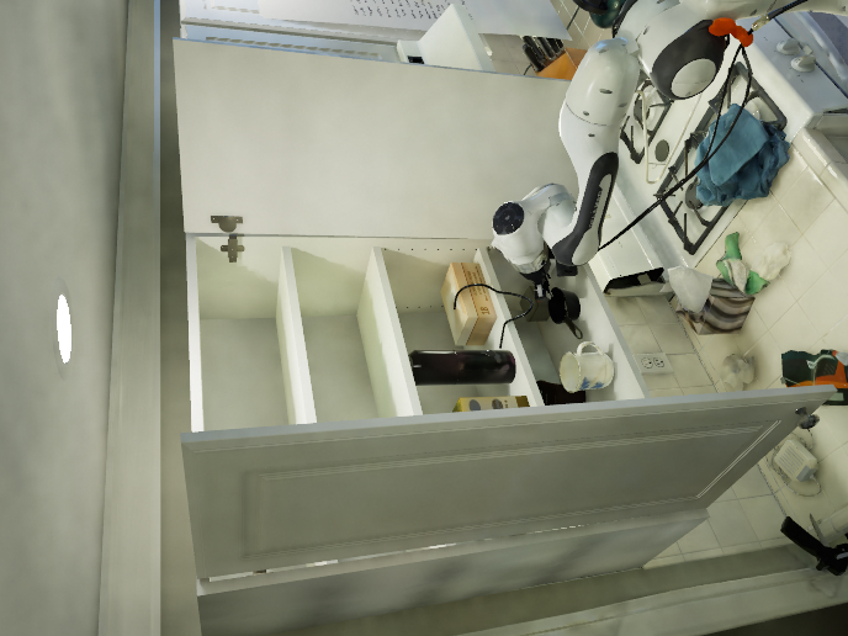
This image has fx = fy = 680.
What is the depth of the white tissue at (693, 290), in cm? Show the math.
Physical span ≈ 10.2 cm
Edge pixels: (669, 281), (708, 296)
Span in pixels = √((708 − 669)² + (296 − 281)²) = 42 px
Depth = focal length × physical span / span in pixels = 680 × 10.2 / 42 = 165.1 cm
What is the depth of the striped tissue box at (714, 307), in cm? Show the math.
Physical span ≈ 16.3 cm
Edge pixels: (698, 335), (729, 283)
Span in pixels = √((729 − 698)² + (335 − 283)²) = 61 px
Depth = focal length × physical span / span in pixels = 680 × 16.3 / 61 = 181.7 cm
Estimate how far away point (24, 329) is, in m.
0.760
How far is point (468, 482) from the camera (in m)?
0.936
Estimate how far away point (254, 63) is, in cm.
120.0
